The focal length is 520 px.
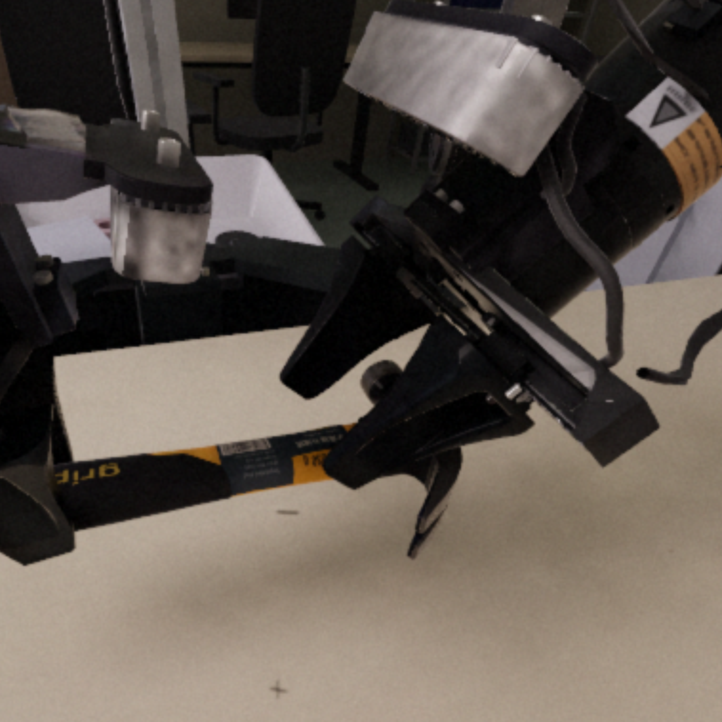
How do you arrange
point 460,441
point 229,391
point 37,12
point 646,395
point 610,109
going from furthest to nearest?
point 37,12 → point 646,395 → point 229,391 → point 460,441 → point 610,109

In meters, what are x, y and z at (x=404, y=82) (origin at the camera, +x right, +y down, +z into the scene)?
(0.009, -0.074, 0.148)

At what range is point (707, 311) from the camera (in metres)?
0.661

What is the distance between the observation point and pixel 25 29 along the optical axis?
1.516 m

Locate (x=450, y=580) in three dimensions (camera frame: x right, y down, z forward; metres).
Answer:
(0.048, 0.128, 0.306)

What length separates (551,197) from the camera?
14.0 centimetres

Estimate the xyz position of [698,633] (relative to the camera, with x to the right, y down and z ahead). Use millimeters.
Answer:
(177, 150, 309)

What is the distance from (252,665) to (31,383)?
0.568ft

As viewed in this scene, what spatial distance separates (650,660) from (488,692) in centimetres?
9.2

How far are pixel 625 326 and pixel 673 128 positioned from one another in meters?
0.460

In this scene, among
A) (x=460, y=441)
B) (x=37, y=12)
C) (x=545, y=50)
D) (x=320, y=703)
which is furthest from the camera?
(x=37, y=12)

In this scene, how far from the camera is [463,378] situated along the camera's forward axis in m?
0.170

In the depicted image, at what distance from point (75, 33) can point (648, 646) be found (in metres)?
2.065

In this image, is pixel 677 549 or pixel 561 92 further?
pixel 677 549

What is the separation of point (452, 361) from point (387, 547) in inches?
7.28

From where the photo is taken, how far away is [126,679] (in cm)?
22.4

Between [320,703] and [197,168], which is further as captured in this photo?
[320,703]

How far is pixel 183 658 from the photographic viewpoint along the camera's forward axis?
23.8cm

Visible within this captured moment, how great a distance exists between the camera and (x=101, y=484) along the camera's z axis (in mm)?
185

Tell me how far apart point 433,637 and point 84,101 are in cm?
198.7

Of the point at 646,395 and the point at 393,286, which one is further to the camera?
the point at 646,395

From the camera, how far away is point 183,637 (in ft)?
0.808

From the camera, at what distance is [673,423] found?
0.470 m
